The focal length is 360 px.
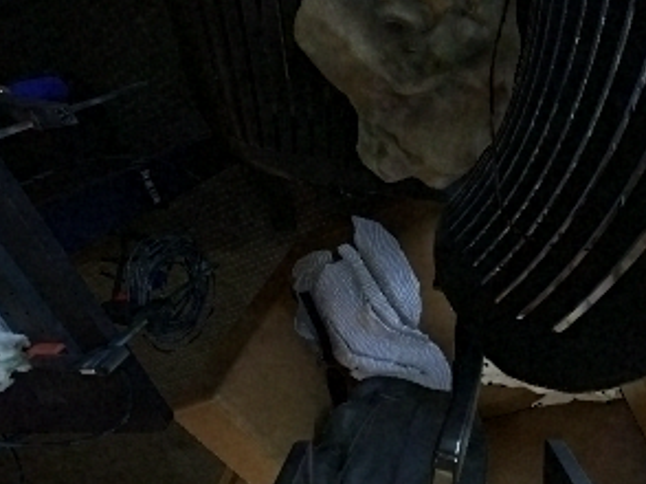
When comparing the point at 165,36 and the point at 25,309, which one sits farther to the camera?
the point at 165,36

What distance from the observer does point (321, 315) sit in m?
0.718

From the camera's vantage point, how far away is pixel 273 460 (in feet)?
2.080

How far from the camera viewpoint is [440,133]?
0.444m

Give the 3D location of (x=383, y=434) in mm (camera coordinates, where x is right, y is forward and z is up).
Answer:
(134, 692, -373)

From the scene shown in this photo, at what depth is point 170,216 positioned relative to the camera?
4.194 ft

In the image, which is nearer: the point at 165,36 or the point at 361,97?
the point at 361,97

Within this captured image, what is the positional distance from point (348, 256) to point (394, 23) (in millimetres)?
370

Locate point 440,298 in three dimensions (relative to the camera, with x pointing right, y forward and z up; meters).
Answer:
(0.242, 0.664, -0.107)

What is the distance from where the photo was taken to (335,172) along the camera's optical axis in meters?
0.576

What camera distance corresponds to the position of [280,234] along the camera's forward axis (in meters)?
1.187

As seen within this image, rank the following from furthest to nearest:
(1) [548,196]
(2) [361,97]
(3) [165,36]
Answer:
(3) [165,36], (2) [361,97], (1) [548,196]

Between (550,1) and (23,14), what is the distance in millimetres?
1302

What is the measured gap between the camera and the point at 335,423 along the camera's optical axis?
664 millimetres

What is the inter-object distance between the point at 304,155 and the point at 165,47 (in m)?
0.653

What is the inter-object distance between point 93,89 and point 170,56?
9.76 inches

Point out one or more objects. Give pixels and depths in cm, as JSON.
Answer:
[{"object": "striped shirt", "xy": [365, 331], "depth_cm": 67.3}]

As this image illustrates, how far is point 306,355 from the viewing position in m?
0.779
